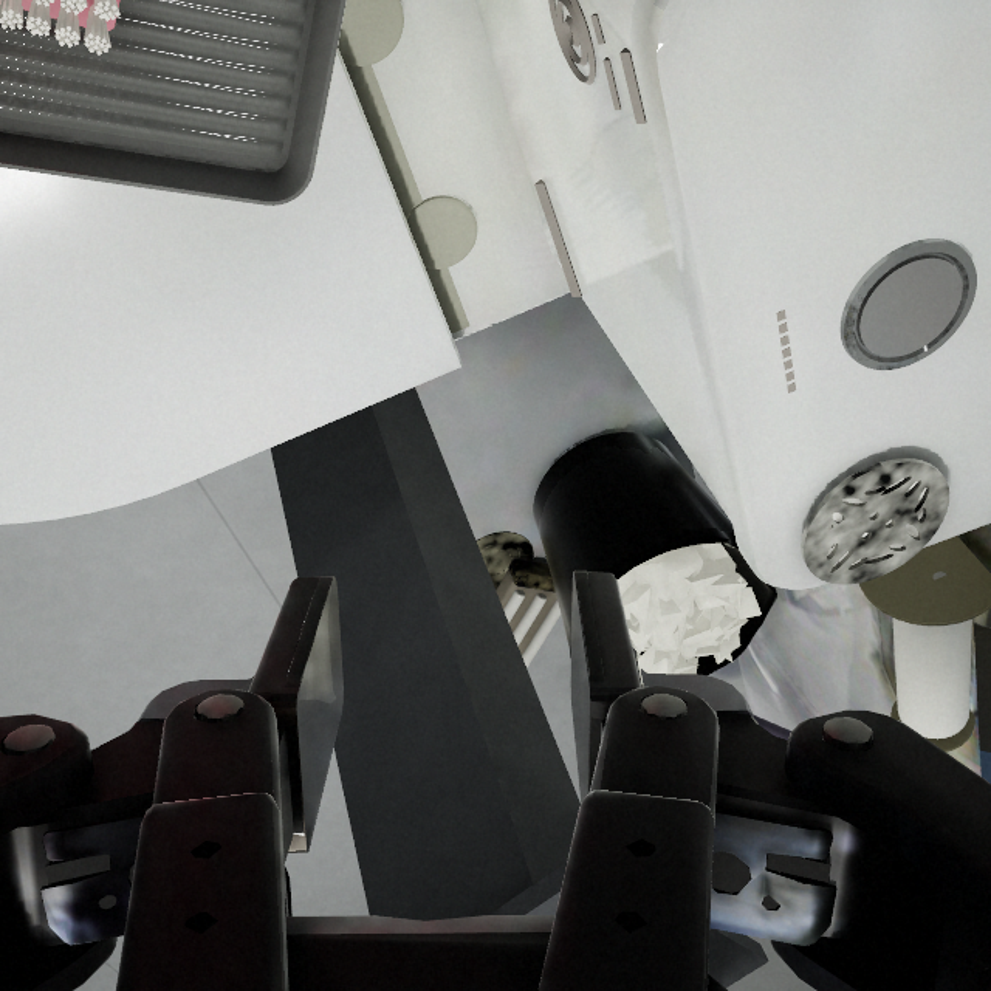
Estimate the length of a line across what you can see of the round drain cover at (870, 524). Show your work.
True span ≈ 8.1 cm
Endpoints: (811, 572), (938, 470)
Span in the image = √((938 − 811)² + (572 − 470)²) = 163 px
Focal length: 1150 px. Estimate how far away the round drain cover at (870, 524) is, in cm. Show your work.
Distance from the camera = focal length × true span ÷ span in the image = 1150 × 8.1 ÷ 163 = 57.1 cm
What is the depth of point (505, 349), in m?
1.41
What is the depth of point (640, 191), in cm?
52.2
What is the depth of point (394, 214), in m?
0.78
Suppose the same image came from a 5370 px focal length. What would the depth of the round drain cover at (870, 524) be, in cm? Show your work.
Distance from the camera = focal length × true span ÷ span in the image = 5370 × 8.1 ÷ 163 = 266.9 cm
